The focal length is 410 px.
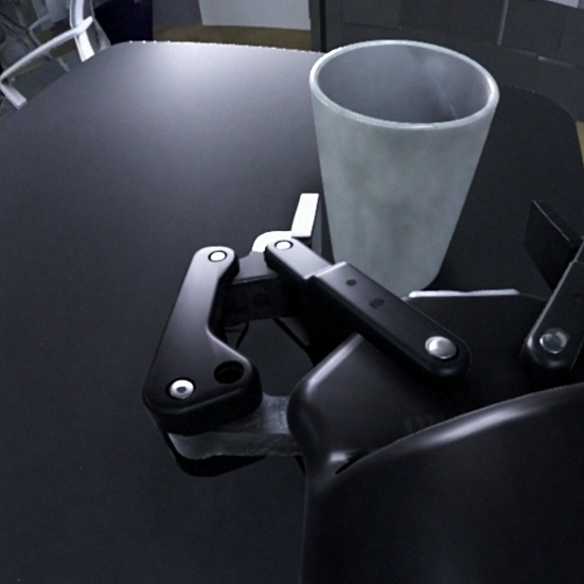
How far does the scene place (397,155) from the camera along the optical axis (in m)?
0.144

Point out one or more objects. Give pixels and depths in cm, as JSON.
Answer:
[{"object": "mug", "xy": [396, 208], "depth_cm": 16.9}]

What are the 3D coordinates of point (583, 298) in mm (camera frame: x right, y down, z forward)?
(68, 5, 80)

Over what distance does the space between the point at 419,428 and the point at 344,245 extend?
15.4cm

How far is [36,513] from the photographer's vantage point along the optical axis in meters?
0.184

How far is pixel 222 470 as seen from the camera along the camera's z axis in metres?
0.087

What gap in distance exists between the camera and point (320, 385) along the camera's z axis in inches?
3.12

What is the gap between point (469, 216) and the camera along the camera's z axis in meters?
0.269

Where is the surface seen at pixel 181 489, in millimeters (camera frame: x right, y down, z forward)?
(-58, 102, 192)

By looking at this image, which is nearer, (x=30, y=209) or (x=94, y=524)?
(x=94, y=524)

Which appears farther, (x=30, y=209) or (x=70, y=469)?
(x=30, y=209)

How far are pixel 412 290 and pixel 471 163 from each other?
94 mm

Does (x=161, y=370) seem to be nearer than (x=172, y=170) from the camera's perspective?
Yes

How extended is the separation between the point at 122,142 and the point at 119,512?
32.4cm

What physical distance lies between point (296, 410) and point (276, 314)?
0.050 m

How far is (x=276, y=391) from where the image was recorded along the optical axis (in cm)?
21.7

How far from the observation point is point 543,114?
331 mm

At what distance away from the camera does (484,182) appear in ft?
0.937
